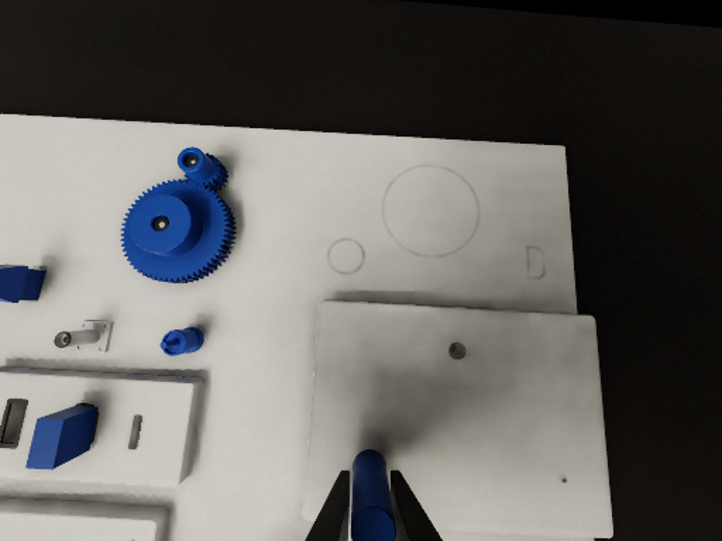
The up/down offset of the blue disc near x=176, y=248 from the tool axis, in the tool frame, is 104 mm up.
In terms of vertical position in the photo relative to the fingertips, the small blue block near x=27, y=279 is further up.
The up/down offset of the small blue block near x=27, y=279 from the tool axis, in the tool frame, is 87 mm up.
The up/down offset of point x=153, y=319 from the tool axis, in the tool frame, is 63 mm up.
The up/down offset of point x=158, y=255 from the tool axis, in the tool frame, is 100 mm up.
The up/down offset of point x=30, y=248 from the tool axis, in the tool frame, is 104 mm up.
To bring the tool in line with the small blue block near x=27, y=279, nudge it left.
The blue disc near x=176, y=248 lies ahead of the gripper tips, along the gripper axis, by 32 mm.
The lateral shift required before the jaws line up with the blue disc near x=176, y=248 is 103 mm to the left.
